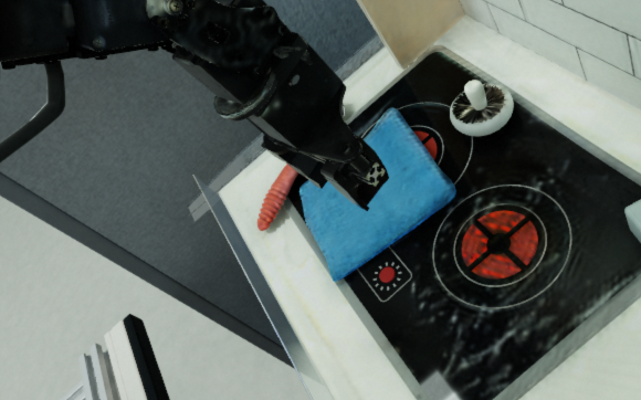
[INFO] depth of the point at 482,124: 42 cm
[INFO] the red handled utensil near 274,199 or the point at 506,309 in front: the point at 506,309
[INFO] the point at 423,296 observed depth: 40 cm
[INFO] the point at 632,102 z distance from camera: 39 cm
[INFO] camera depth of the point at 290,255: 48 cm
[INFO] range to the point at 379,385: 38 cm
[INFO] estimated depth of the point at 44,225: 181 cm
